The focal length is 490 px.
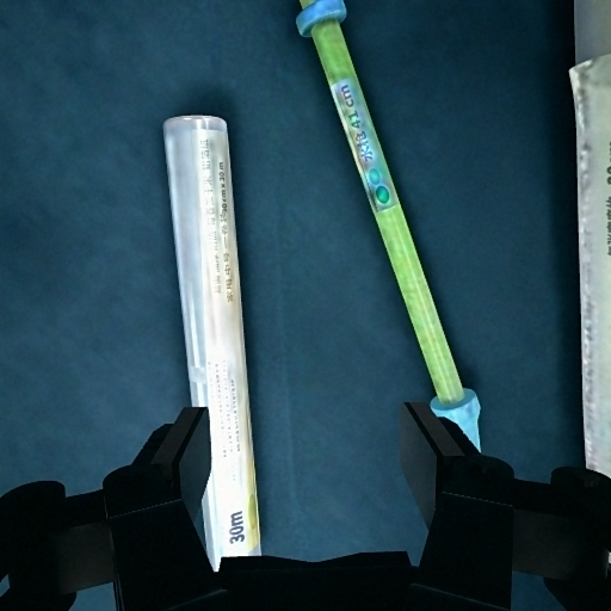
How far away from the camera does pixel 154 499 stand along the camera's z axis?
0.313 ft

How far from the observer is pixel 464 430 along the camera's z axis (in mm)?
327

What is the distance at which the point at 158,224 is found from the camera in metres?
0.33

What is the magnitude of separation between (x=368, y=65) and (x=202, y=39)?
0.349 feet

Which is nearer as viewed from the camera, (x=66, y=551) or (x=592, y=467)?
(x=66, y=551)

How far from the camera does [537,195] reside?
327mm

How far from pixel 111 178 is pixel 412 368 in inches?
9.55

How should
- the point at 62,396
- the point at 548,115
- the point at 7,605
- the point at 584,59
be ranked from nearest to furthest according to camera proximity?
the point at 7,605, the point at 584,59, the point at 548,115, the point at 62,396

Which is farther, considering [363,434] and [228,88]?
[363,434]

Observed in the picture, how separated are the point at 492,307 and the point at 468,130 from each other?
4.69 inches

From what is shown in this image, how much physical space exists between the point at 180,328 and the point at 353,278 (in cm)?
12.6

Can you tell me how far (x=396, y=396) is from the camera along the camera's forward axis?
352 mm

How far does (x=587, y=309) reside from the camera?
12.51 inches

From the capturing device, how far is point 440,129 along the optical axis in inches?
12.61

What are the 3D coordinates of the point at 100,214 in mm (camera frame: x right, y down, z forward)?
(-138, -61, 331)

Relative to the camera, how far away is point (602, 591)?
96 mm

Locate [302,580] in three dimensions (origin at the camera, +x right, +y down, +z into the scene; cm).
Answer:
(0.0, 4.2, 7.5)
